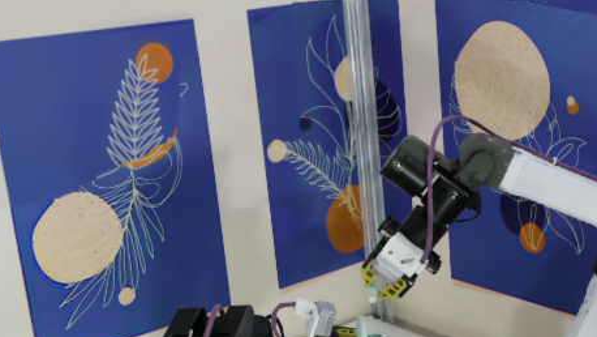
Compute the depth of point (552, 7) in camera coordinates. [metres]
Approximately 1.47 m
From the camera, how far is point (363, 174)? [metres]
Approximately 1.96 m
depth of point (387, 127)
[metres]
Approximately 1.90 m
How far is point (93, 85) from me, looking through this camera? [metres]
Approximately 1.58 m
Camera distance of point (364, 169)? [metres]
Approximately 1.94 m
